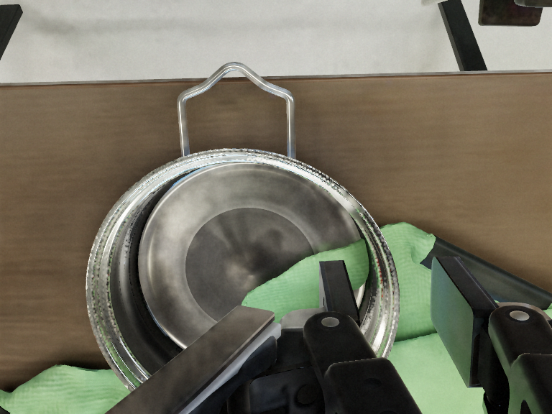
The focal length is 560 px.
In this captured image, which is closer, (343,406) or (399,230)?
(343,406)

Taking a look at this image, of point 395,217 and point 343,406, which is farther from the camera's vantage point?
point 395,217

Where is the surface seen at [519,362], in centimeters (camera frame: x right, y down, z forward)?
(4.4, 2.8, 10.2)

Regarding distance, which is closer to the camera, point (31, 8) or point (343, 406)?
point (343, 406)

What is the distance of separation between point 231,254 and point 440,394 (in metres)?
0.10

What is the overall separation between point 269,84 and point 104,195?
78mm

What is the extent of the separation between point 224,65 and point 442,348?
127 mm

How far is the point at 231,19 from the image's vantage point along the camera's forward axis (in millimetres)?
856

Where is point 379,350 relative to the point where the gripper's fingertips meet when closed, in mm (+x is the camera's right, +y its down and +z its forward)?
(0, 22, 9)

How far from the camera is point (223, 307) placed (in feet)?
0.68

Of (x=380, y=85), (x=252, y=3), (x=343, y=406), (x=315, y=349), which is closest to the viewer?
(x=343, y=406)

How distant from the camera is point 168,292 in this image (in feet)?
0.69

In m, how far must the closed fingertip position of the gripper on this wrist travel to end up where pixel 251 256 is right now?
0.05

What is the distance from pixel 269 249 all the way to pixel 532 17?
12.9 cm

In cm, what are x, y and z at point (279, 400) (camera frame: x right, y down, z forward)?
(0.1, 4.1, 11.9)

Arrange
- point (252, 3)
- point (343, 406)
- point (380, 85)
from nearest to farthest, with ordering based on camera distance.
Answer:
point (343, 406) → point (380, 85) → point (252, 3)

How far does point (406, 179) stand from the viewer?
0.652 ft

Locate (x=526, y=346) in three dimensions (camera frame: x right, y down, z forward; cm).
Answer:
(5.0, 2.8, 11.2)

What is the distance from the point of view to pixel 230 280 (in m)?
0.21

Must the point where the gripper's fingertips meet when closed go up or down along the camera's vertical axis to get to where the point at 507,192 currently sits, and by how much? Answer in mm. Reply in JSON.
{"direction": "up", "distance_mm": 30}

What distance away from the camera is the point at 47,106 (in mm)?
192

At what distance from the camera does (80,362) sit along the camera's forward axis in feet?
0.72

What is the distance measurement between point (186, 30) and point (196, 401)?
0.83 m

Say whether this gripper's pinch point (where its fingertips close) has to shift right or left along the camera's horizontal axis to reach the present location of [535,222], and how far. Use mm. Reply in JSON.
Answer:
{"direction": "right", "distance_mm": 61}

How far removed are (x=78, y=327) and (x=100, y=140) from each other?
0.07m

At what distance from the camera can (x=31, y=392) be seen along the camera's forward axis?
0.706 ft

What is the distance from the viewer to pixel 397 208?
0.20 meters
